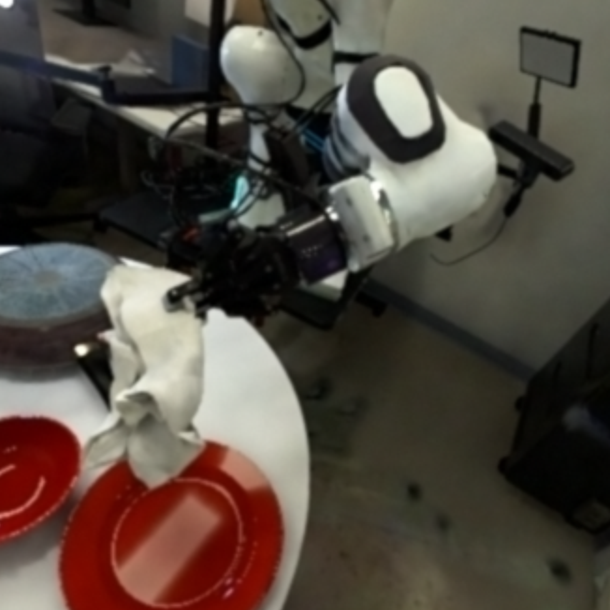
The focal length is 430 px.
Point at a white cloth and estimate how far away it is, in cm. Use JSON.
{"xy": [167, 410], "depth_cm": 34.9}
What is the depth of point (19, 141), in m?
1.56
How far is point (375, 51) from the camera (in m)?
0.52
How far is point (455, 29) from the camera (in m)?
1.53
